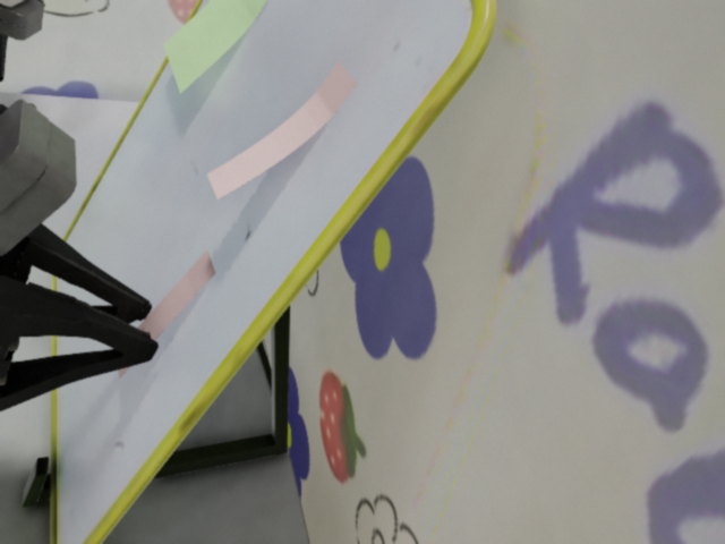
Need the closer of the pink sticky note @ [168, 309] and the black whiteboard stand @ [279, 337] to the camera. Reply in plain English. -> The pink sticky note is closer.
is the camera less than 63 centimetres away from the spot at [239, 286]
Reply YES or NO. -> YES
For this image, is the camera closer to the spot at [222, 297] or not, when compared with the spot at [261, 409]? Reply YES or NO. -> YES
The spot at [240, 194] vs the green sticky note @ [221, 20], which is nearer the lens? Reply in plain English. -> The spot at [240, 194] is closer to the camera.
how far away is the spot at [301, 247] from the camera in this shot
Reply in plain English. -> Somewhere near 23.6 centimetres.
